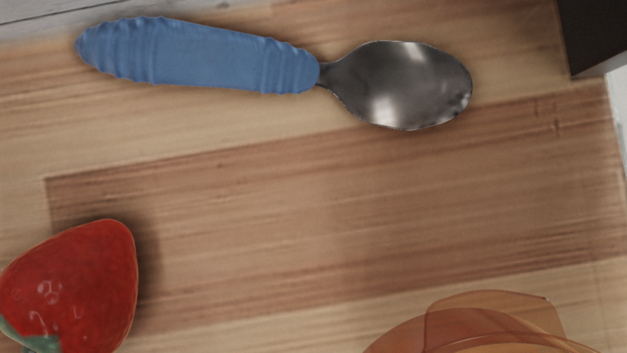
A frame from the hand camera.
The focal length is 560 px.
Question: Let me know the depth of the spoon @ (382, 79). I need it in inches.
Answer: 7.9 in

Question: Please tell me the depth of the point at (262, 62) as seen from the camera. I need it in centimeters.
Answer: 18.5 cm

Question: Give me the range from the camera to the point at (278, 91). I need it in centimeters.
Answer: 18.9 cm

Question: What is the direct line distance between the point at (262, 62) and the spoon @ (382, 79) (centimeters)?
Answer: 4.4 cm

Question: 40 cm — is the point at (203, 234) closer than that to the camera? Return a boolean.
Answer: True

